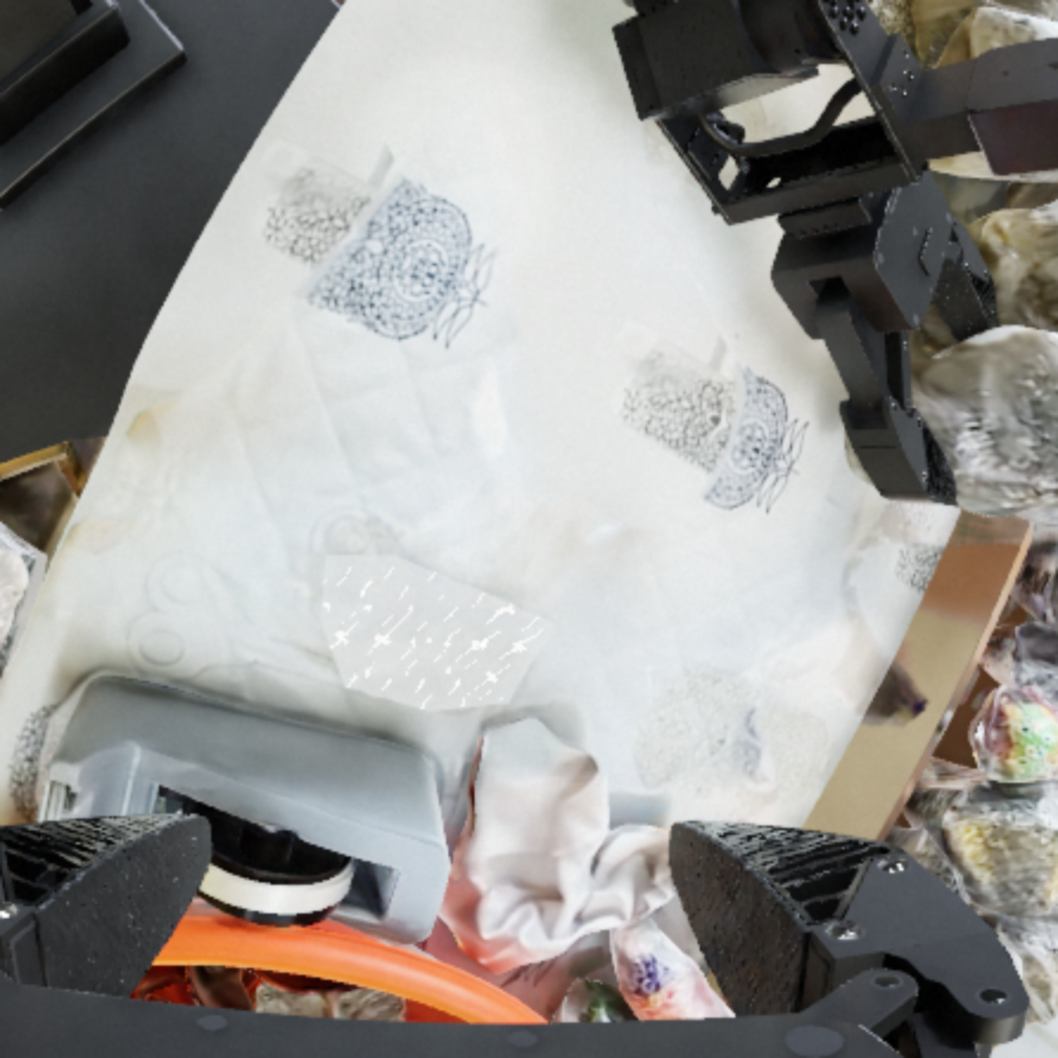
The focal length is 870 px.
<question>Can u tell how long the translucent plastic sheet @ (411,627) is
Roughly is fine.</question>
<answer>Probably 4 inches.</answer>
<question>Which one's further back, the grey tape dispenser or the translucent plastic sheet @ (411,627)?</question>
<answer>That would be the translucent plastic sheet.</answer>
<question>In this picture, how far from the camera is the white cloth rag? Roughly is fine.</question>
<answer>Roughly 17 inches.</answer>
